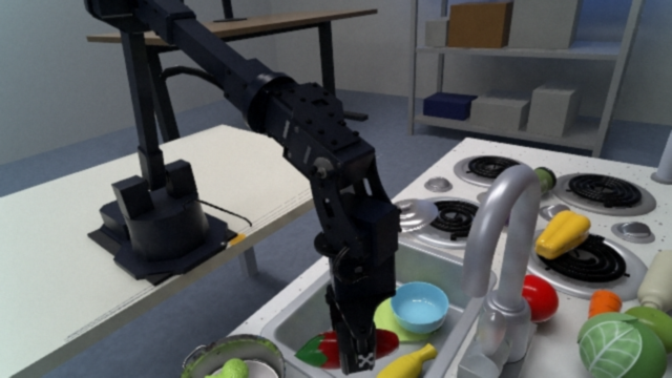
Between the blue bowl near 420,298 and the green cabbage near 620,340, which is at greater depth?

The blue bowl is further away.

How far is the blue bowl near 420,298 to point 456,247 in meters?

Estimated: 0.089 m.

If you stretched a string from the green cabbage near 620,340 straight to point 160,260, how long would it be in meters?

That's roughly 0.531 m.

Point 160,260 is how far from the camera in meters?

Estimated at 0.535 m.

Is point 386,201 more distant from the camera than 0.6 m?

no

